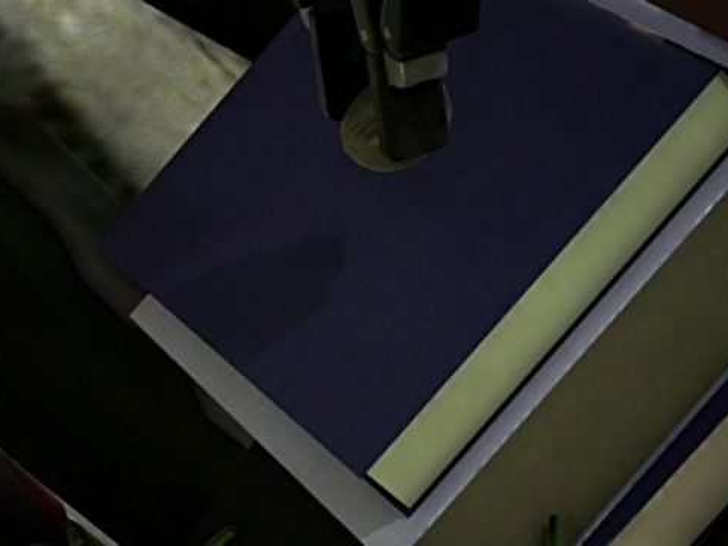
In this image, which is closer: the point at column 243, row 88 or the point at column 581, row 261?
The point at column 581, row 261 is nearer the lens.
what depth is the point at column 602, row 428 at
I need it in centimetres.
The point at column 602, row 428 sits about 91.9 cm away.
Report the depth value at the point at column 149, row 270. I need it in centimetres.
The point at column 149, row 270 sits about 105.3 cm away.
